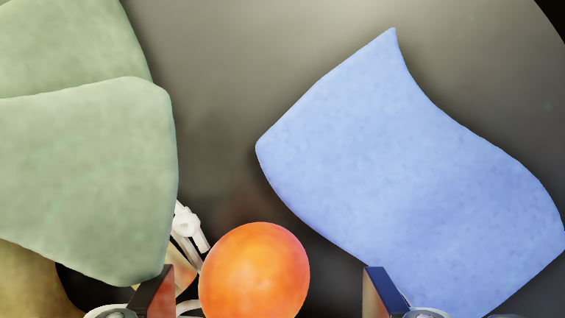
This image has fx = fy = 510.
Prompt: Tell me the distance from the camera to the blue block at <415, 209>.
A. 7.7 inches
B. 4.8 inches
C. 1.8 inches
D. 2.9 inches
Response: A

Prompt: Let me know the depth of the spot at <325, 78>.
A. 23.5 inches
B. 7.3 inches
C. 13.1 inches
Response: B

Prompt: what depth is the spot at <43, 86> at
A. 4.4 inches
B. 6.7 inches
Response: B

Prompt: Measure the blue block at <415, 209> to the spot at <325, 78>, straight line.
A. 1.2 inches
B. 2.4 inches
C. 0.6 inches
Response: B

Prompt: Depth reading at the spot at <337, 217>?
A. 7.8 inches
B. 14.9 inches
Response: A

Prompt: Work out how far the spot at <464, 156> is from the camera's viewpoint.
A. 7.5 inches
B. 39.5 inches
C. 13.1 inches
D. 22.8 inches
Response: A

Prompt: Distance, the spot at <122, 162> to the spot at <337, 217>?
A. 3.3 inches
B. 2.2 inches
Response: A

